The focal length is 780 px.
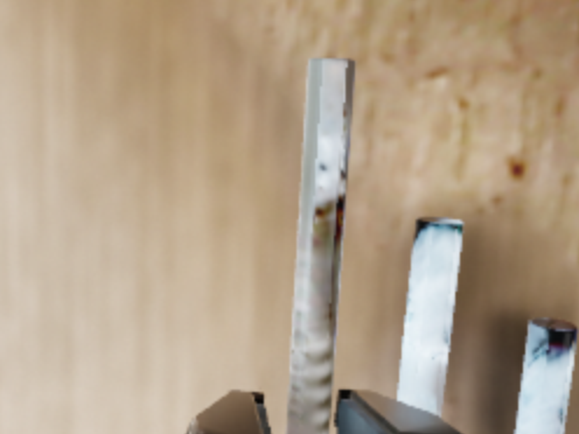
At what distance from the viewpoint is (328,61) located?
3.81 inches

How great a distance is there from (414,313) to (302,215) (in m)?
0.035

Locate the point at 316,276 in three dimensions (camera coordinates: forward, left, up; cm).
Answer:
(10.0, -0.3, -0.8)

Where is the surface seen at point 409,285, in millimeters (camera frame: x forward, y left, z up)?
(127, -19, -11)

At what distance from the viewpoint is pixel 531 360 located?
12.9cm

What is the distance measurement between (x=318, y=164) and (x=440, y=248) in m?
0.033

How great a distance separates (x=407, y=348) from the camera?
12.7 centimetres

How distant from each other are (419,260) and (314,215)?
3.1 cm

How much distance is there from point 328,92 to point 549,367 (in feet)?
0.204

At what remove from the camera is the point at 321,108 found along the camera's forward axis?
98 mm

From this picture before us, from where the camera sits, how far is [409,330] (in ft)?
0.416

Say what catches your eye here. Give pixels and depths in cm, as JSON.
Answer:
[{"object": "long screw", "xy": [325, 192], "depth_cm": 9.9}]

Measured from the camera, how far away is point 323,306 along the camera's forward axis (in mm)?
101

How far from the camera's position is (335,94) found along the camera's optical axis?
3.83 inches

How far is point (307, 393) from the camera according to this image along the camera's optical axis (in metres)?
0.102
